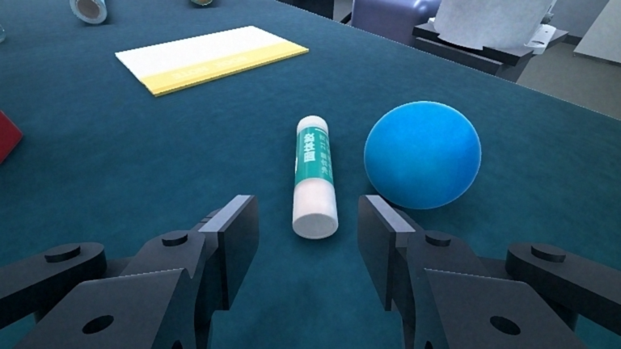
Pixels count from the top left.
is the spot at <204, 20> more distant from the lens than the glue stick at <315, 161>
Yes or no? Yes
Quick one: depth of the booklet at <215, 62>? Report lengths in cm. 32.2 centimeters
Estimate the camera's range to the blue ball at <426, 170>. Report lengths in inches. 4.9 inches
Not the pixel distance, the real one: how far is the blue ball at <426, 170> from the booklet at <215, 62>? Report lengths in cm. 30.0 centimeters
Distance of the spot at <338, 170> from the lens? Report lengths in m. 0.191 meters
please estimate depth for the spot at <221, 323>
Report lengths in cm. 11.6 centimeters
